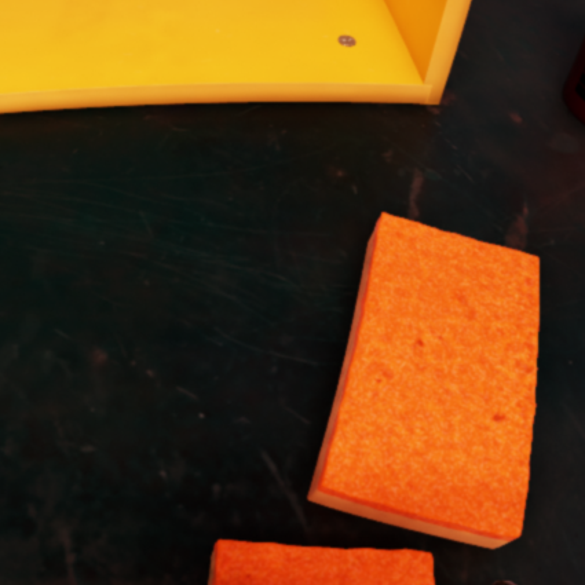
Which one is less deep in the scene, the point at (x=61, y=540) or the point at (x=192, y=223)? -> point at (x=61, y=540)
Which one is less deep in the scene, the point at (x=421, y=416) or the point at (x=46, y=264)? -> point at (x=421, y=416)
Which one is less deep in the scene, the point at (x=106, y=342) or the point at (x=227, y=109)? -> point at (x=106, y=342)
distance from camera to the point at (x=70, y=84)? (in cm) Number only. -> 31.4
